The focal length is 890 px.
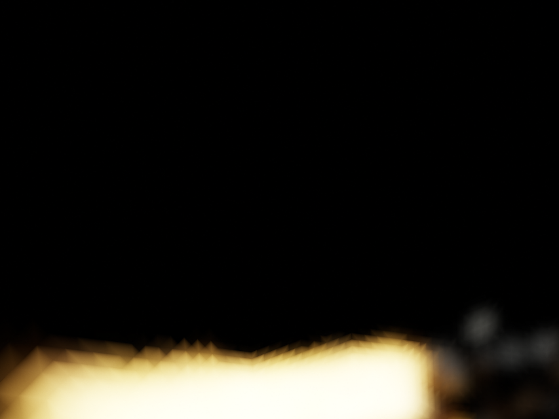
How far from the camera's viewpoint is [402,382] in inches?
107.58

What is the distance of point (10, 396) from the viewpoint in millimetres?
2586

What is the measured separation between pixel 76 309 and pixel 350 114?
37.85 inches

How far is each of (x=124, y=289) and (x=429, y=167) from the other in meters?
0.947

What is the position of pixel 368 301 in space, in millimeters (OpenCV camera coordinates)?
(266, 275, 2653)

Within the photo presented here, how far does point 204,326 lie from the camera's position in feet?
8.555

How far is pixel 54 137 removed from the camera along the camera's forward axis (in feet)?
7.941

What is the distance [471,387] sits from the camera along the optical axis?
276.6 cm

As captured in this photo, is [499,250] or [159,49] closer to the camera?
[159,49]

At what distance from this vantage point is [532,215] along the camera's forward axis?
2.650 meters

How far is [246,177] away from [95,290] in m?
0.541

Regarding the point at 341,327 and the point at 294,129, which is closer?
the point at 294,129

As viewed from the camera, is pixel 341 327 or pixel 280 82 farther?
pixel 341 327

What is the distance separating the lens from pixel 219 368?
2.647 m

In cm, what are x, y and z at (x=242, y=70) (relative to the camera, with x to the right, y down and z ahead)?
(-10.1, -38.3, 243.9)

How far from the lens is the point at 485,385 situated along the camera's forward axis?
277.1 centimetres

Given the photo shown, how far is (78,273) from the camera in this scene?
2.522m

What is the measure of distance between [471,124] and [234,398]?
1.073 m

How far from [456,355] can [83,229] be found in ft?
3.900

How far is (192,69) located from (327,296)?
775 millimetres

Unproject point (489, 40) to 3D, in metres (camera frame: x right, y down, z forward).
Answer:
(0.593, -0.476, 2.505)
